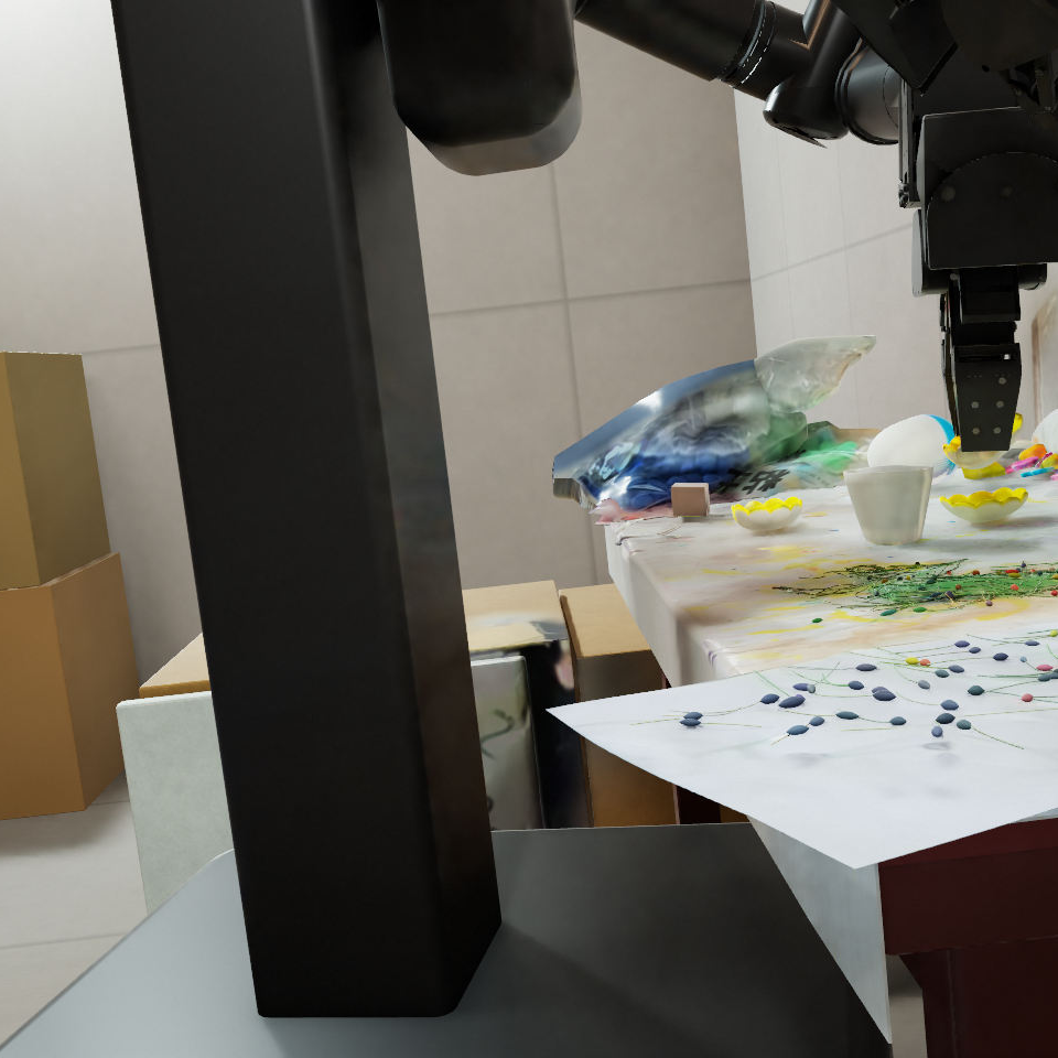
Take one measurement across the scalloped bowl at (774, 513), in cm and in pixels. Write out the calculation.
Real size ≈ 5.2 cm
Opposite edges: (734, 518), (801, 511)
Size in pixels = √((801 − 734)² + (518 − 511)²) = 67 px
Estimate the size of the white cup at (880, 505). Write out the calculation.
Real size ≈ 5.0 cm
Opposite edges: (853, 505), (927, 505)
Size in pixels = 927 − 853 = 74 px
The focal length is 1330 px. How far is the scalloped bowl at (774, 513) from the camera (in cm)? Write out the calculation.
Distance = focal length × real size / size in pixels = 1330 × 5.2 / 67 = 103.2 cm
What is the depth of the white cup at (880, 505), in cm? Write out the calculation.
Distance = focal length × real size / size in pixels = 1330 × 5.0 / 74 = 89.9 cm
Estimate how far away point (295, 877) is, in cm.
90.1
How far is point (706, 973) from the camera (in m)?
0.914
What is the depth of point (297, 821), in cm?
89.5
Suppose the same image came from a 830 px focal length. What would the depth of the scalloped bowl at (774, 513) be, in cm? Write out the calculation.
Distance = focal length × real size / size in pixels = 830 × 5.2 / 67 = 64.4 cm
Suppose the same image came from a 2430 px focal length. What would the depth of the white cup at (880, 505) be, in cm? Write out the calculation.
Distance = focal length × real size / size in pixels = 2430 × 5.0 / 74 = 164.2 cm
